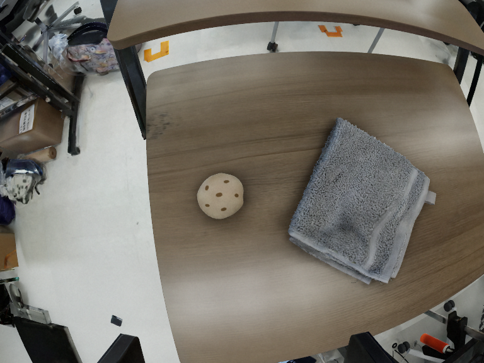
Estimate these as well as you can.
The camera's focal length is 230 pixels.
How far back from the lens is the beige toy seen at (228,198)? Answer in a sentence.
The photo places the beige toy seen at (228,198) at a depth of 251 millimetres.
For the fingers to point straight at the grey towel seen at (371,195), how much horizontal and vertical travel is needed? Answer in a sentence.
Along its own axes, the gripper should go toward the grey towel seen at (371,195) by 159 millimetres to the right and 54 millimetres up.
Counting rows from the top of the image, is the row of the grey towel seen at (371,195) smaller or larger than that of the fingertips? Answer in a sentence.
The row number is smaller for the grey towel seen at (371,195).
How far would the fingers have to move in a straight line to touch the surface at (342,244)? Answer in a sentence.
Measured at the fingertips, my distance to the surface at (342,244) is 224 millimetres.
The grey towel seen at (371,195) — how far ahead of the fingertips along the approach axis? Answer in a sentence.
To be level with the grey towel seen at (371,195), the gripper must still advance 170 millimetres.
